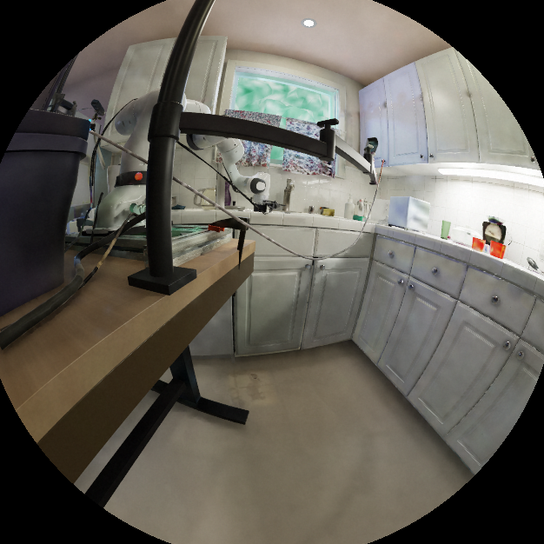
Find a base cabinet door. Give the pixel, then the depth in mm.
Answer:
[420, 315], 784 mm

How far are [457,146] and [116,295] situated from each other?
152.2cm

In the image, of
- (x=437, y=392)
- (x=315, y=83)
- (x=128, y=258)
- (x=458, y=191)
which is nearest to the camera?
(x=128, y=258)

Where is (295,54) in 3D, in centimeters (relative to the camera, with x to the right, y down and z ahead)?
(21.2, -190.5, 98.6)

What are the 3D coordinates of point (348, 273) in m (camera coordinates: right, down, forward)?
(0.450, 0.008, 1.123)

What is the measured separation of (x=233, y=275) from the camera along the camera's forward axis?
0.402 m

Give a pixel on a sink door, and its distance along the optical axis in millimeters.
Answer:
(334, 295), 1142 millimeters

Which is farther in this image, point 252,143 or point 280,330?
point 252,143

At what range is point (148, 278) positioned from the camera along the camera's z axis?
20.0 centimetres

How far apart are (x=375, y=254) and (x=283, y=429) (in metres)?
1.100

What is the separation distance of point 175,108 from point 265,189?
931mm

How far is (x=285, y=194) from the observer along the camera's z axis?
4.672 ft

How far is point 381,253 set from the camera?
1.066 meters

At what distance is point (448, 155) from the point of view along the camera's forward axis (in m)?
0.706

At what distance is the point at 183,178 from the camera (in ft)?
4.135

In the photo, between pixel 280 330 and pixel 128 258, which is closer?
pixel 128 258

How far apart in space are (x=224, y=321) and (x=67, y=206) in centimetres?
93.1

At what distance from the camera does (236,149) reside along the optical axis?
2.489 ft

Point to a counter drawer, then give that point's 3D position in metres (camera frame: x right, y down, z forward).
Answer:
(447, 279), at (0.769, 0.033, 0.640)

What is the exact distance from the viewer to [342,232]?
1038mm
